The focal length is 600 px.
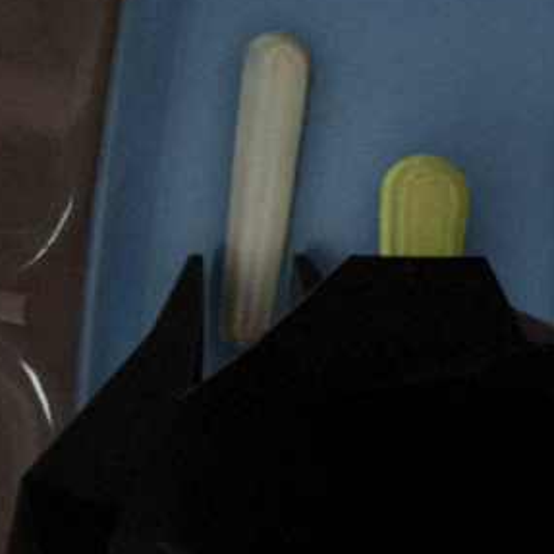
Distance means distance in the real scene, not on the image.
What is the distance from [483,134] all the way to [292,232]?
0.056 m

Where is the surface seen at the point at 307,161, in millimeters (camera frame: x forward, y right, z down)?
(151, 8, -30)

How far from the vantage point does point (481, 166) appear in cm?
14.7

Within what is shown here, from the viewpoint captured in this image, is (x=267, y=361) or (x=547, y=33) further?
(x=547, y=33)

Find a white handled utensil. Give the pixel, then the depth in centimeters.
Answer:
[259, 155], 14.4 centimeters

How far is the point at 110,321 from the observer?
0.152 meters

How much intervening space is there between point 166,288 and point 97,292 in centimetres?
2.0

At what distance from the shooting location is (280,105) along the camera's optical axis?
0.142 m

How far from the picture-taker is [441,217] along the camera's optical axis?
0.147 meters

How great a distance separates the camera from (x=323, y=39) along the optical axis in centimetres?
14.6

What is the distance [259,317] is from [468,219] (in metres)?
0.059

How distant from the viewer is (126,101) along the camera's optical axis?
0.463 feet

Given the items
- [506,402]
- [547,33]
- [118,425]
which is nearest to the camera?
[506,402]

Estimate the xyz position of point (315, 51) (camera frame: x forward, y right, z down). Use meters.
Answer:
(0.147, 0.011, -0.058)

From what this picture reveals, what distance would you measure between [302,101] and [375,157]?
24 millimetres

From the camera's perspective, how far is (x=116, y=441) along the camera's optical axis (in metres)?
0.079

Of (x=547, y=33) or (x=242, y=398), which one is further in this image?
(x=547, y=33)

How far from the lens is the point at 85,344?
0.147m
